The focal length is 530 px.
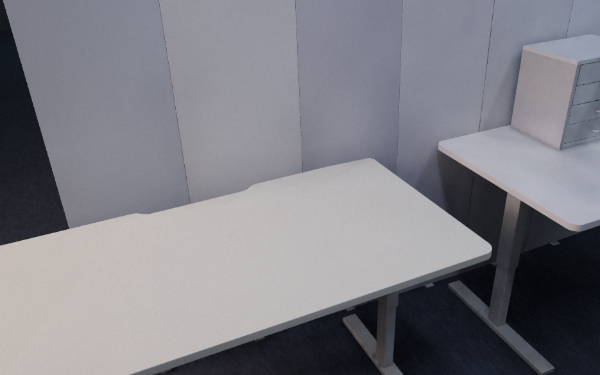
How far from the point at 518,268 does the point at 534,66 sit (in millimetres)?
1039

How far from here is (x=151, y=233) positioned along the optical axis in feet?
5.40

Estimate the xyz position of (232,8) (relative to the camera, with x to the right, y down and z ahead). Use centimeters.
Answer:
(-20.6, -54.7, 161.2)

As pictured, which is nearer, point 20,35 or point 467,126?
point 20,35

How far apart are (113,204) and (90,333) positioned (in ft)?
1.83

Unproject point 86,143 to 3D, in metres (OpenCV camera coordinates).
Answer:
(-0.655, -0.135, 1.607)

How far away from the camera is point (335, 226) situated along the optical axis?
5.378 ft

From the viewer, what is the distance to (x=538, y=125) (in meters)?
2.11

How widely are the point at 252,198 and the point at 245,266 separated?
37.8cm

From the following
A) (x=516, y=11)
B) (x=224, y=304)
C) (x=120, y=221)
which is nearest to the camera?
(x=224, y=304)

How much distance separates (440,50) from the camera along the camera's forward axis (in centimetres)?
197.3

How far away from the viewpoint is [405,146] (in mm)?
2101

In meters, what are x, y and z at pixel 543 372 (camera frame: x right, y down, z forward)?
(0.919, 0.698, 2.015)

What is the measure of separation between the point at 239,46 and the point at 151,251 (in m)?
0.69

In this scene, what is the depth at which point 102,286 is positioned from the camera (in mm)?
1424

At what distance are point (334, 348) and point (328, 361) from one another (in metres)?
0.07

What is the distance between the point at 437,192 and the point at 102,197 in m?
1.36

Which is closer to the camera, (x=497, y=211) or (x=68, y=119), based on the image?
(x=68, y=119)

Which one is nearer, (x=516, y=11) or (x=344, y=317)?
(x=516, y=11)

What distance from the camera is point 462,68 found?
6.731 ft

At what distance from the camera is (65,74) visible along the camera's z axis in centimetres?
149.9

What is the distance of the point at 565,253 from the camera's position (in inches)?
106.45

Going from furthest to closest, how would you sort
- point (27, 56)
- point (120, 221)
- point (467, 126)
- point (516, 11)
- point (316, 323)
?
point (316, 323)
point (467, 126)
point (516, 11)
point (120, 221)
point (27, 56)
